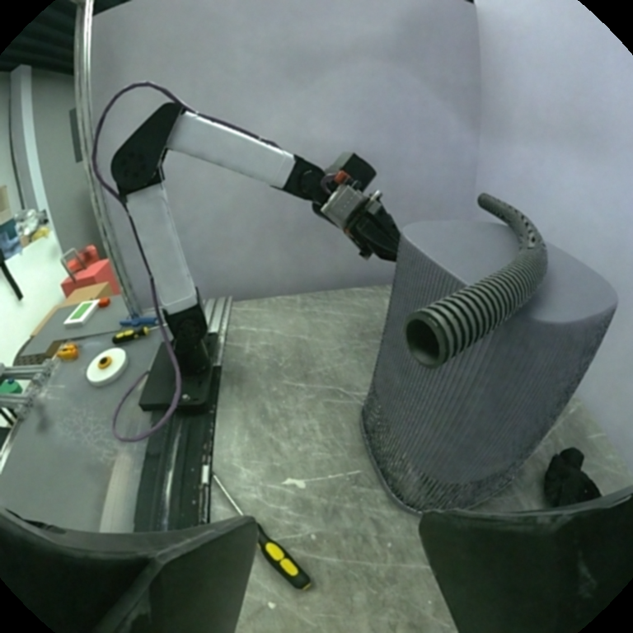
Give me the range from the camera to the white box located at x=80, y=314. 694 mm.
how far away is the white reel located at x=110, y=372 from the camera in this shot 501 mm.
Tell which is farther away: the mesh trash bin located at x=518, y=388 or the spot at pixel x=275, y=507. The spot at pixel x=275, y=507.
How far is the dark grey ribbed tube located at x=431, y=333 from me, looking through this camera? 125 mm.
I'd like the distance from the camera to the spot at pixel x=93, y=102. 393 mm.
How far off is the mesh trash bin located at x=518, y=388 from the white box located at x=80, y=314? 1055 mm.
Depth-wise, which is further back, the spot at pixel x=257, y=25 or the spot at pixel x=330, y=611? The spot at pixel x=257, y=25.
